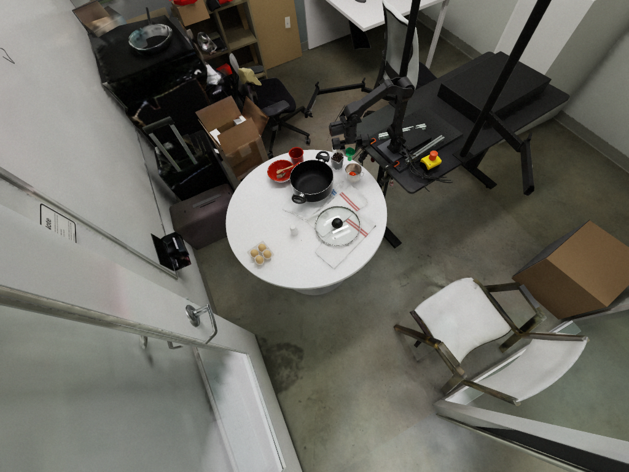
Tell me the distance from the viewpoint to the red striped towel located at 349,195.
Roughly 1.58 metres
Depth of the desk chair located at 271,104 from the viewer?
Roughly 2.40 metres
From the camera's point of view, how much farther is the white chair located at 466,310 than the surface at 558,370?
Roughly 0.45 metres
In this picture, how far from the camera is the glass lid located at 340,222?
Roughly 1.44 metres
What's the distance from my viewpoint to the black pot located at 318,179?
Roughly 1.65 metres
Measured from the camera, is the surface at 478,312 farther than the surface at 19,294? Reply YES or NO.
YES
